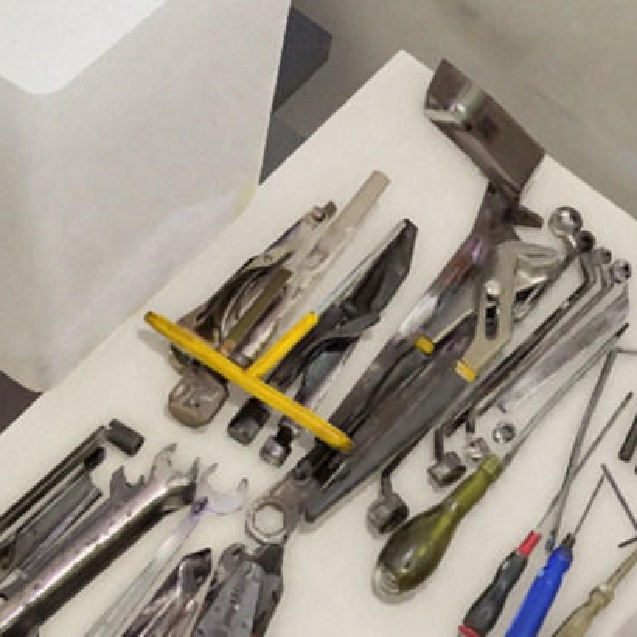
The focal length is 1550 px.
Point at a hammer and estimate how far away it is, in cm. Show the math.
Position in the image: (477, 121)
Edge pixels: (431, 80), (534, 183)
Size in the image = √((534 − 431)² + (183 − 80)²) = 146 px
Real size ≈ 10.7 cm
Depth = focal length × real size / size in the image = 1550 × 10.7 / 146 = 113.6 cm
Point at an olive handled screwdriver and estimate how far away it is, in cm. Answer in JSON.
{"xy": [396, 566], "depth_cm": 93.6}
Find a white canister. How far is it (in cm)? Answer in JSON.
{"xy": [109, 48], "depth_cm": 73.0}
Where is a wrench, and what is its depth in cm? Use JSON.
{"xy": [125, 600], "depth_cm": 92.9}
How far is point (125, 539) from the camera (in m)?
0.95
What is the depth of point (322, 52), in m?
1.13
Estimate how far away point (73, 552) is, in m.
0.94
